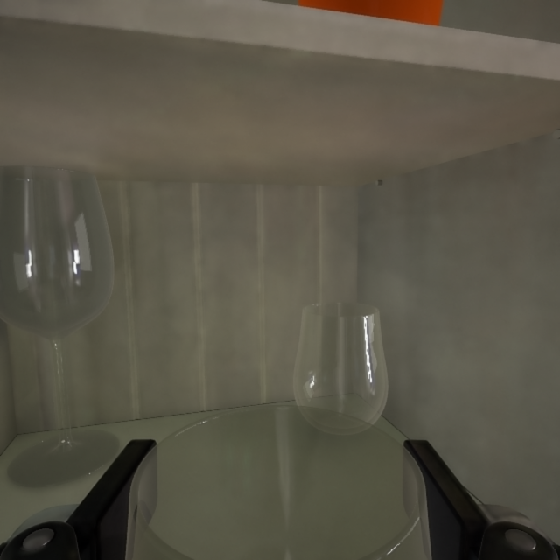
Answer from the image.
Of the clear glass seen at [321, 372] and the wine glass seen at [49, 295], which is a longer way from the camera? Answer in a sentence.
The clear glass is the farther one.
What is the depth value of the spot at [535, 248]? Roughly is fine. Tell me briefly.
Roughly 9 inches.
is the camera less than 5.9 inches away from the spot at [498, 4]
no
Let me know the depth of the spot at [457, 276]. Roughly is fine. Tell me briefly.
Close to 11 inches.
How far is the wine glass seen at [49, 295] to the clear glass seen at [321, 372]? Roughly is fine. Tell me briefly.
Around 9 inches, point to point.
How far back from the lens is the spot at [545, 414]? Roughly is fine. Answer in a sentence.
The camera is 8 inches from the spot at [545, 414].
Which one is less deep in the scene, the spot at [97, 509] or the spot at [549, 273]? Answer in a sentence.
Pretty sure it's the spot at [97, 509].
Give me the range from the camera to the spot at [484, 257]. Roughly is fine. Answer in a sentence.
Its depth is about 10 inches.
